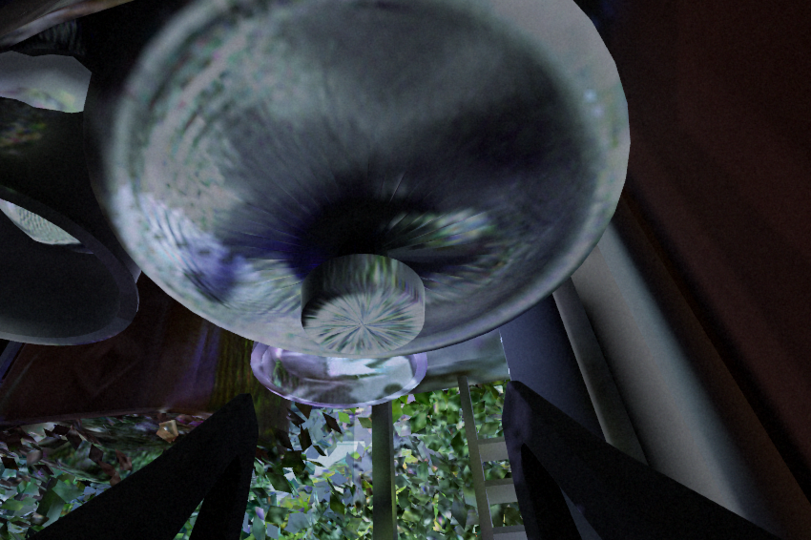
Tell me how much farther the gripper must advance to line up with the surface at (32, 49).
Close to 324 millimeters.
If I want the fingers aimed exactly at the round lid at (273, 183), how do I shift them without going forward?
Go 31 millimeters left and 44 millimeters up.
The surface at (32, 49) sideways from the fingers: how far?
I'd say 279 millimeters left.
